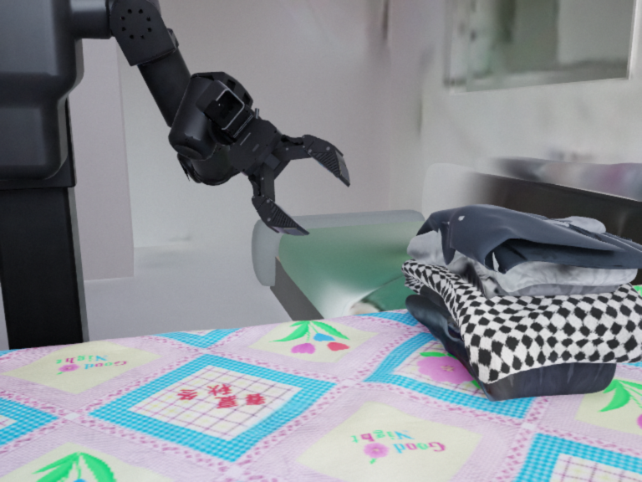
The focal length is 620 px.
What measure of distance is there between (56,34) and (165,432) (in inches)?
27.21

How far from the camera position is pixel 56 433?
73.1 cm

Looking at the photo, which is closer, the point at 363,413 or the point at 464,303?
the point at 363,413

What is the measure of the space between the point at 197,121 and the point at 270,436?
50.2 cm

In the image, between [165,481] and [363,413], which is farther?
[363,413]

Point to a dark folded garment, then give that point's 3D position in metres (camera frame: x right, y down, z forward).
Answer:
(515, 247), at (0.229, 0.007, 0.733)

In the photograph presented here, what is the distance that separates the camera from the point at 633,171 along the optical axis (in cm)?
203.5

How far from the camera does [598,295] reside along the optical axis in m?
0.789

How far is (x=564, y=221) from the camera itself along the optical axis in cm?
81.3

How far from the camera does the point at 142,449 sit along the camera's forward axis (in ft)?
2.293

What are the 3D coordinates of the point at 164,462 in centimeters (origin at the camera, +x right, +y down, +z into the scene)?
(-17.0, 24.0, 67.6)

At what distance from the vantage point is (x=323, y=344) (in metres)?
0.985

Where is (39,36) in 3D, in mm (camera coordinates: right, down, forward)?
(-462, -336, 1025)

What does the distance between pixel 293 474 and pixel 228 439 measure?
103 millimetres

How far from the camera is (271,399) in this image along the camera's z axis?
2.654ft

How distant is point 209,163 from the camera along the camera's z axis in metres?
1.094

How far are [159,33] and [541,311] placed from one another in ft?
2.537

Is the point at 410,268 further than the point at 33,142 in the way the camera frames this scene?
No
